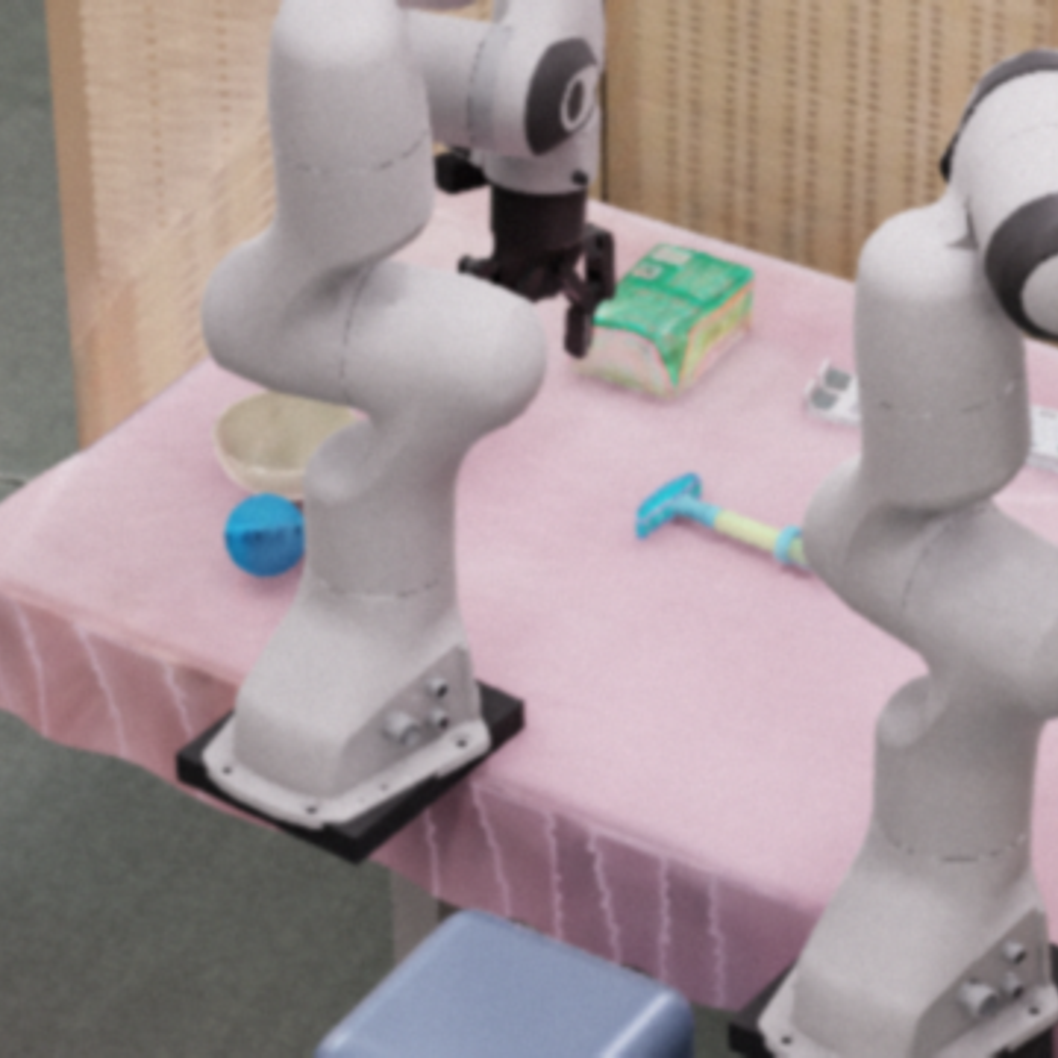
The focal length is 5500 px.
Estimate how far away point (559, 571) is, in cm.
429.0
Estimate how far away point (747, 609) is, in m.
4.243
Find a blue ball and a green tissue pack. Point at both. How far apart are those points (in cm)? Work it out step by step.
Blue ball: pixel (274, 533), depth ≈ 425.2 cm
Green tissue pack: pixel (648, 336), depth ≈ 446.1 cm
Difference across the image ≈ 33.7 cm
Depth difference = 446.1 - 425.2 = 20.9 cm
Straight-line distance = sqrt(difference across the image^2 + depth difference^2) = sqrt(33.7^2 + 20.9^2) = 39.7 cm
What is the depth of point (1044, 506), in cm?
434.4
